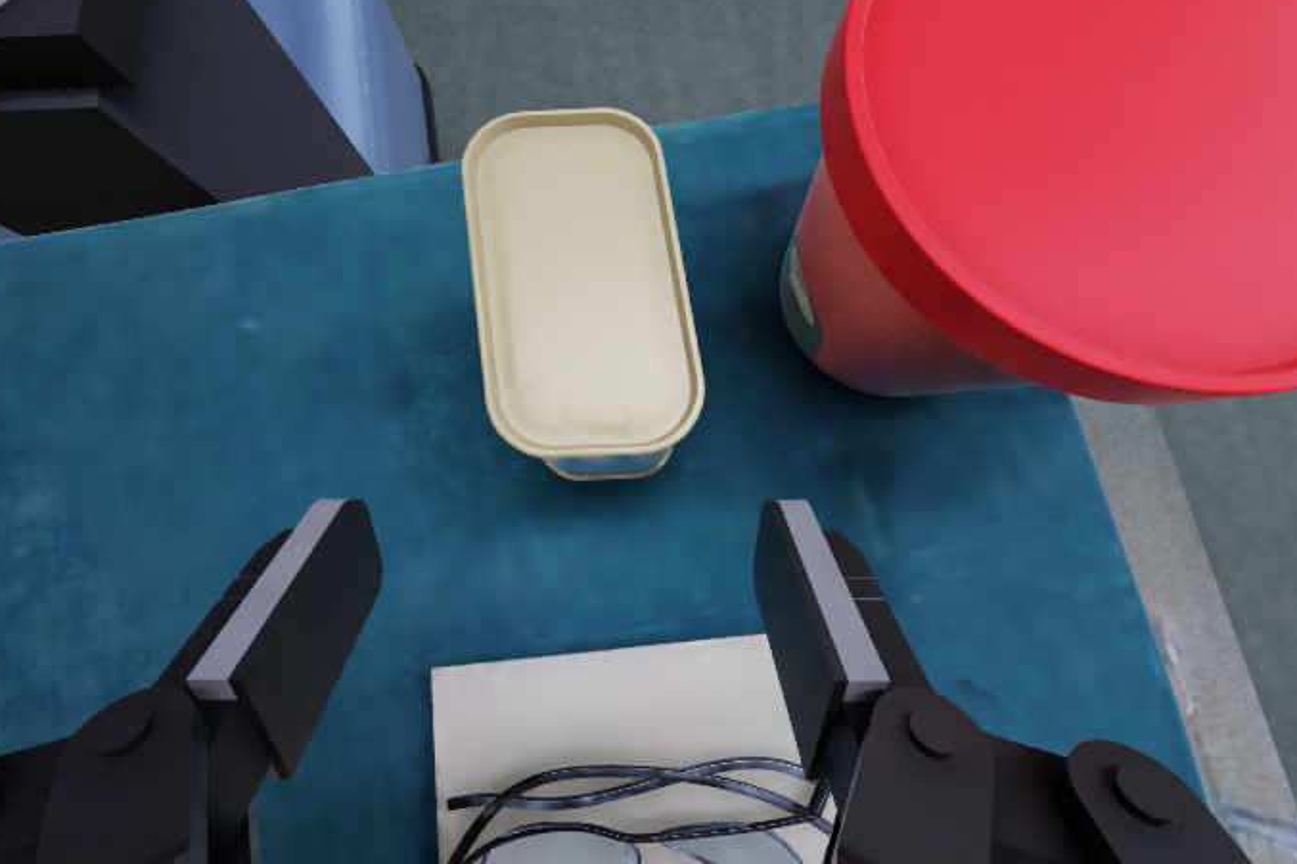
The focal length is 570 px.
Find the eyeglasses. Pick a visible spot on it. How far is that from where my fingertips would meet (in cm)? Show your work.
Where the fingertips would meet: pixel (566, 532), depth ~ 10.8 cm
Eyeglasses: pixel (750, 851), depth ~ 17.7 cm
Forward = object depth - fingertip depth = 17.7 - 10.8 = 6.9 cm
Right of the fingertips ~ 5.0 cm
Down from the fingertips ~ 11.4 cm
Distance = sqrt(forward**2 + right**2 + down**2) = sqrt(6.9**2 + 5.0**2 + 11.4**2) = 14.2 cm
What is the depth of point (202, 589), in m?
0.207
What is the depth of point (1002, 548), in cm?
20.7
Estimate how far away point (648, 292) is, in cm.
13.7
